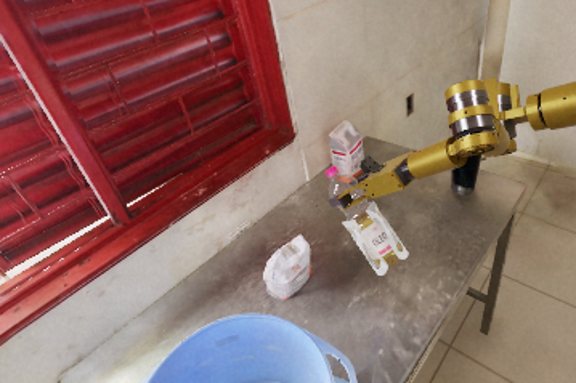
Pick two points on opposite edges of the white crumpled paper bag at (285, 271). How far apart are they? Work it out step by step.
Real size: about 14.6 cm
Endpoints: (266, 291), (309, 248)
Size in pixels = sqrt((309 - 266)^2 + (291 - 248)^2) = 61 px
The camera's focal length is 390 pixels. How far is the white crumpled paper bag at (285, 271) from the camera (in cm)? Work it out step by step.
Distance = focal length * real size / size in pixels = 390 * 14.6 / 61 = 93.3 cm
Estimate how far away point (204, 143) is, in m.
1.09
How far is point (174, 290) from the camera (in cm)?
97.2
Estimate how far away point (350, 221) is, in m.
0.84
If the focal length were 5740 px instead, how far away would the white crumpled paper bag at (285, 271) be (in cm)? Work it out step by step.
Distance = focal length * real size / size in pixels = 5740 * 14.6 / 61 = 1373.8 cm
